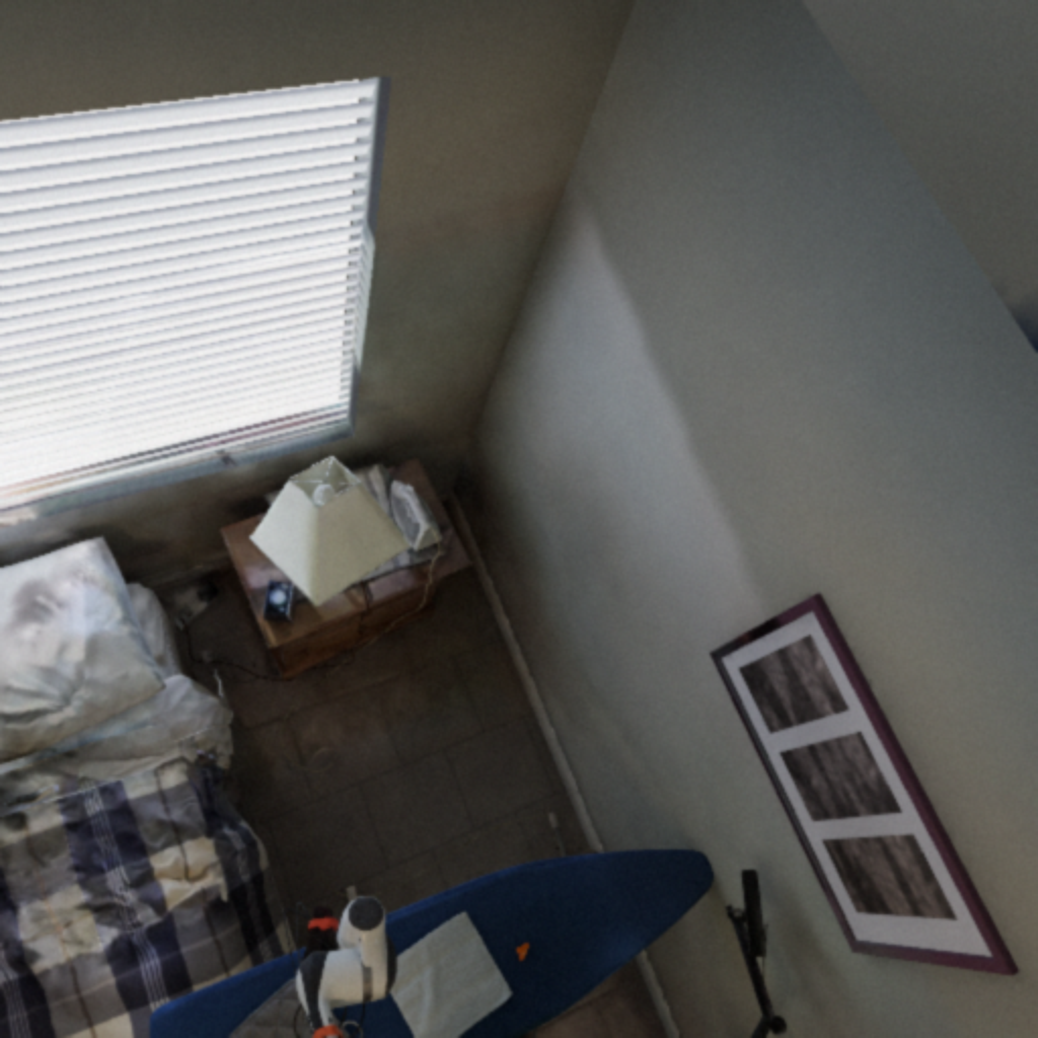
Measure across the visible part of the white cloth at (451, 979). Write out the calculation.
Real span ≈ 23.4 cm
Endpoints: (399, 1010), (490, 956)
Apparent span = √((490 - 399)² + (1010 - 956)²) = 106 px
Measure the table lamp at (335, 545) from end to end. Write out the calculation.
Real span ≈ 29.9 cm
Endpoints: (285, 486), (363, 577)
Apparent span = √((363 - 285)² + (577 - 486)²) = 120 px
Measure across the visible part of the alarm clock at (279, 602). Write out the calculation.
Real span ≈ 11.4 cm
Endpoints: (277, 622), (283, 581)
Apparent span = √((283 - 277)² + (622 - 581)²) = 41 px
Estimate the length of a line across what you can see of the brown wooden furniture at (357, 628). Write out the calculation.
Real span ≈ 37.6 cm
Endpoints: (308, 649), (411, 605)
Apparent span = √((411 - 308)² + (649 - 605)²) = 112 px
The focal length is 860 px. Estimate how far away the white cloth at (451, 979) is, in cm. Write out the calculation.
Depth = focal length × real span / apparent span = 860 × 23.4 / 106 = 189.8 cm
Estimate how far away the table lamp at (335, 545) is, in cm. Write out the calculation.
Depth = focal length × real span / apparent span = 860 × 29.9 / 120 = 214.3 cm
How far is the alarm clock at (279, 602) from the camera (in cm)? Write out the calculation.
Depth = focal length × real span / apparent span = 860 × 11.4 / 41 = 239.1 cm
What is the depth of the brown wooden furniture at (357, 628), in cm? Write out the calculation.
Depth = focal length × real span / apparent span = 860 × 37.6 / 112 = 288.7 cm
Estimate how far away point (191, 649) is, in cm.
300.9
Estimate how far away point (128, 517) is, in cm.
249.8
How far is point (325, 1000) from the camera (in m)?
1.568
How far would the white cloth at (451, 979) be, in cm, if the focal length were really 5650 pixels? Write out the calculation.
Depth = focal length × real span / apparent span = 5650 × 23.4 / 106 = 1247.3 cm
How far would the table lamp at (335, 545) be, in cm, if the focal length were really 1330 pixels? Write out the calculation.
Depth = focal length × real span / apparent span = 1330 × 29.9 / 120 = 331.4 cm
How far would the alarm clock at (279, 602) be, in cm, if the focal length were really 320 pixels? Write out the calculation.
Depth = focal length × real span / apparent span = 320 × 11.4 / 41 = 89.0 cm
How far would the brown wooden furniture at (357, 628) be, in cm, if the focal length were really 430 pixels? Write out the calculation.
Depth = focal length × real span / apparent span = 430 × 37.6 / 112 = 144.4 cm
